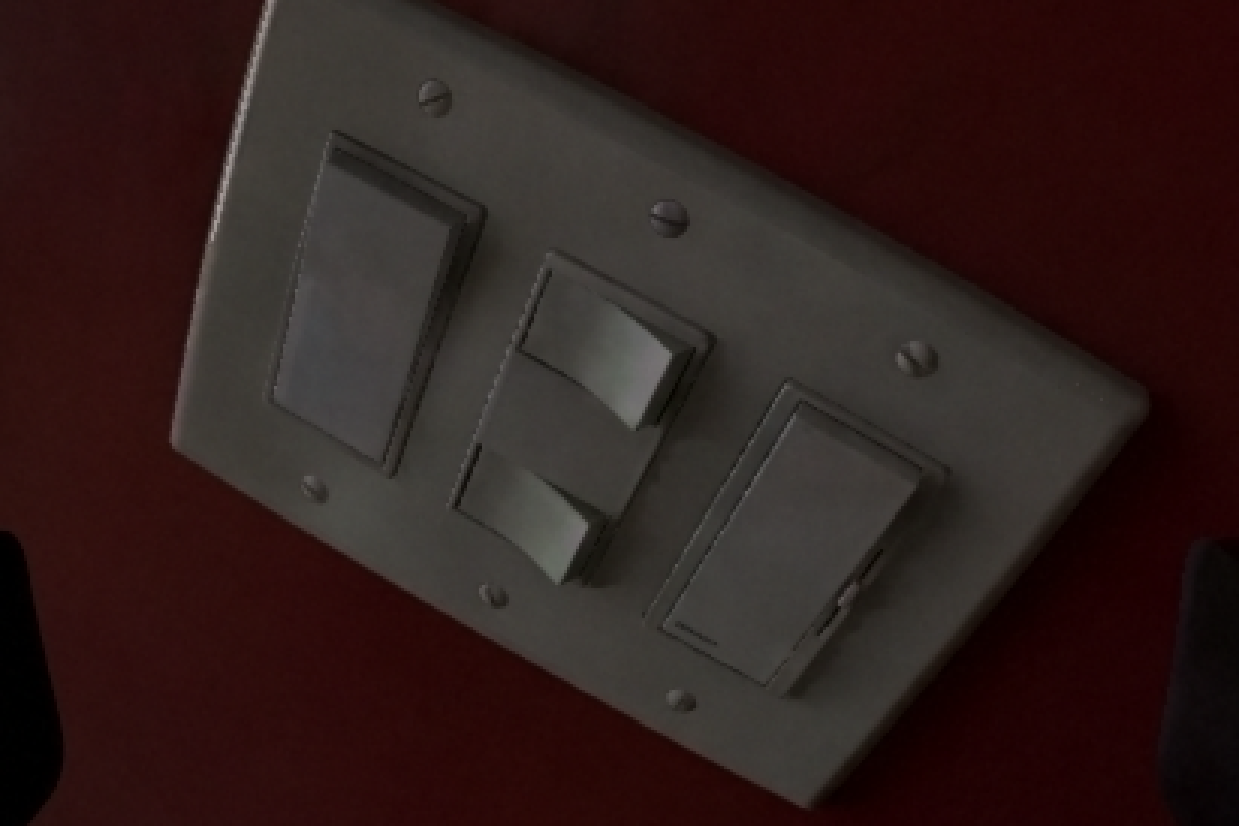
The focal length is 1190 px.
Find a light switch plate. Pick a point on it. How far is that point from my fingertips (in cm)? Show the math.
Where the fingertips would meet: pixel (601, 596), depth ≈ 9.4 cm
Light switch plate: pixel (553, 179), depth ≈ 19.7 cm
Ahead = object depth - fingertip depth = 19.7 - 9.4 = 10.3 cm
Right of the fingertips ≈ -1.4 cm
Down from the fingertips ≈ -5.5 cm
Distance = √(ahead² + right² + down²) = √(10.3² + (-1.4)² + (-5.5)²) = 11.8 cm
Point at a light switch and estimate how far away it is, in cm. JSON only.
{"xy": [363, 215], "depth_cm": 20.5}
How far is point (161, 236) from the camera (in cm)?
23.9
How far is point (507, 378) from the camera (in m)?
0.218
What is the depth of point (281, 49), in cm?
19.9
